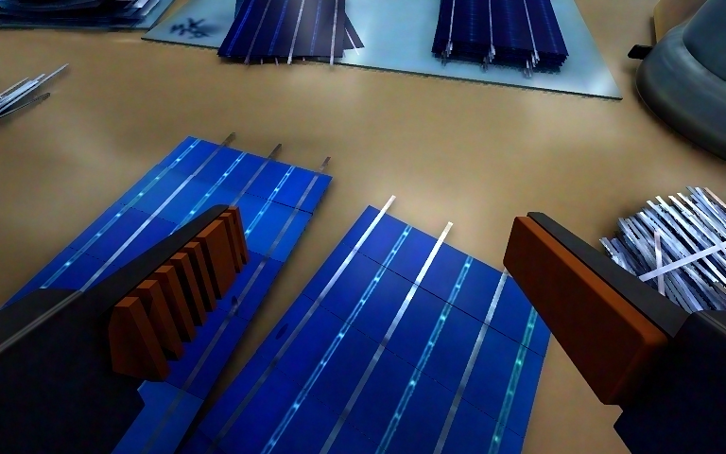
[request] Distance of the pale blue-gray mat at (397, 27) from the lens (cm)? Round it. Say it as you would aloud.
[reply] twenty-nine centimetres
[request] Is the arm lined up on pixel (295, 168), give or take 3.3 centimetres?
[reply] no
[request] I'd like the distance from the camera to pixel (295, 168). Use cm. Round it. Say it as you would aloud.
[reply] eighteen centimetres
[request] vertical gripper-frame offset to the blue solar cells at (523, 57) (cm)? Round it. Say it as you would aloud.
[reply] up by six centimetres
[request] State the lateral offset of the pale blue-gray mat at (397, 27) with respect to the gripper tips. Use cm. Round it. Say it as you would aloud.
[reply] right by two centimetres
[request] Is the blue solar cells at (523, 57) rightward of where the gripper currently is?
[reply] yes
[request] Required end-effector translation to pixel (616, 53) (cm)? Round it. Say it as you would aloud.
[reply] right by twenty-three centimetres / up by six centimetres / forward by twenty-seven centimetres
[request] Left or right of the claw is pixel (683, 153)?
[reply] right
